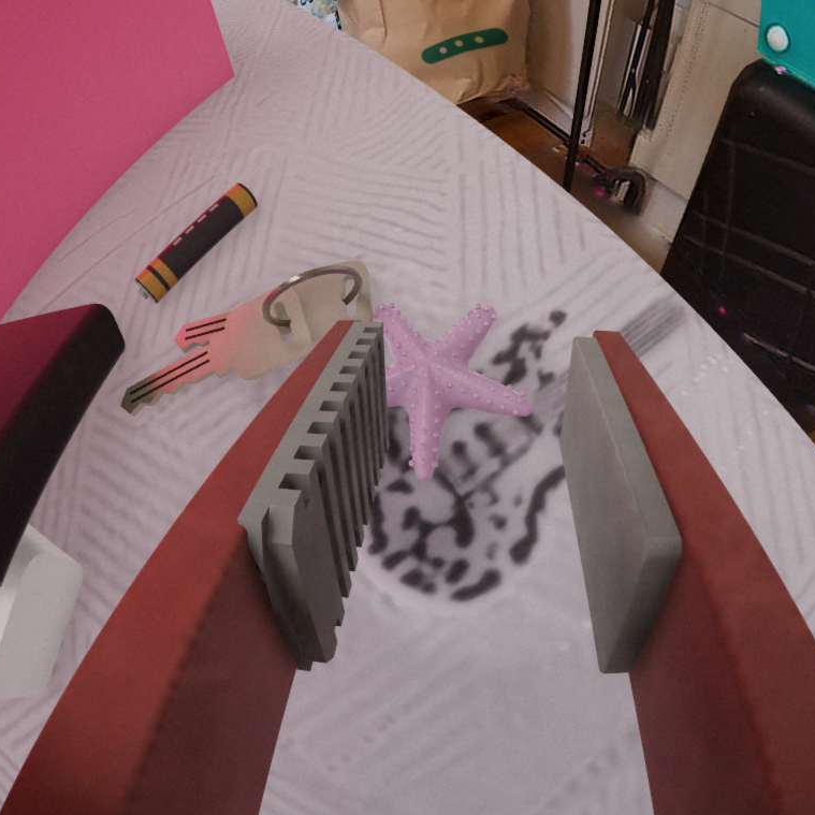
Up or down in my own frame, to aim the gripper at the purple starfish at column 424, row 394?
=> Down
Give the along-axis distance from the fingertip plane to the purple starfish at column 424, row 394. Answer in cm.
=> Approximately 3.2 centimetres
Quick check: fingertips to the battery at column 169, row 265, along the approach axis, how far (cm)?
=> Approximately 6.4 centimetres
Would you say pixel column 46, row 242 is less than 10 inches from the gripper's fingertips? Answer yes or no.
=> Yes
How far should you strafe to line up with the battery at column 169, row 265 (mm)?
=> Left by 89 millimetres
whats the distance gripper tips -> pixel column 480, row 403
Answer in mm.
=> Approximately 42 millimetres
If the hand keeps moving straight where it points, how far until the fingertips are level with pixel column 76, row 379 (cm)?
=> Approximately 2.3 centimetres
